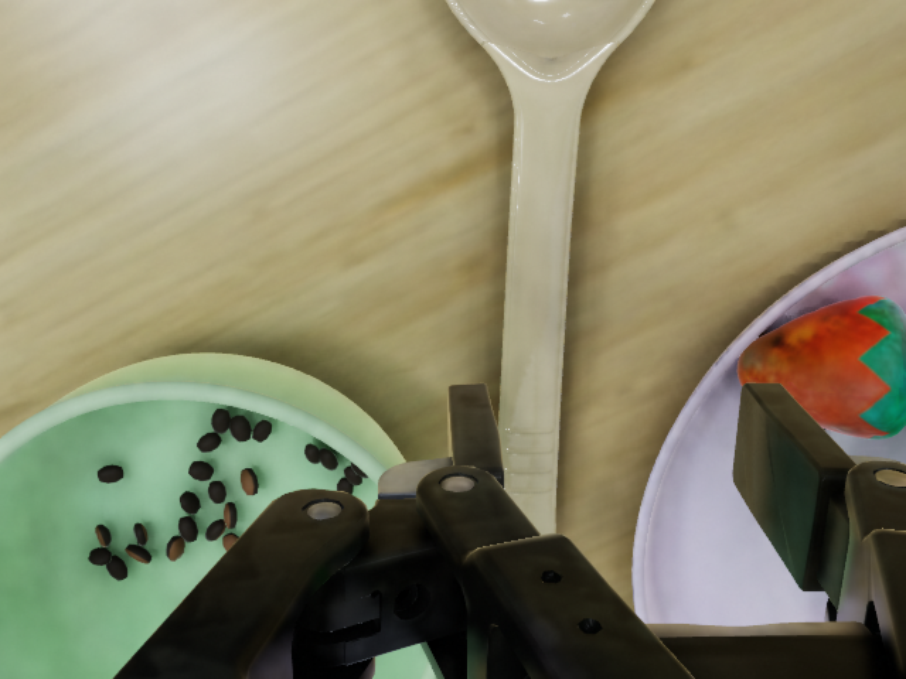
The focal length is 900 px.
Where is pixel [480, 163] relative to my fingertips, in my own frame? Reply in plain English. Answer: To get to pixel [480, 163]: 0.019 metres to the left, 0.032 metres up and 0.123 metres forward.
Lateral offset, tool tip to pixel [166, 302]? Reply in plain English. Answer: Close to 0.121 metres to the left.
Do we move right or left to line up with pixel [823, 160]? Reply in plain English. Answer: It's right for pixel [823, 160].
In the end effector frame, what up/down move lines me up with pixel [823, 160]? Reply in plain English. Answer: Estimate: 0.032 metres up.
How much distance separates the camera from pixel [166, 302]? Reply in plain English. Answer: I'd say 0.291 metres.
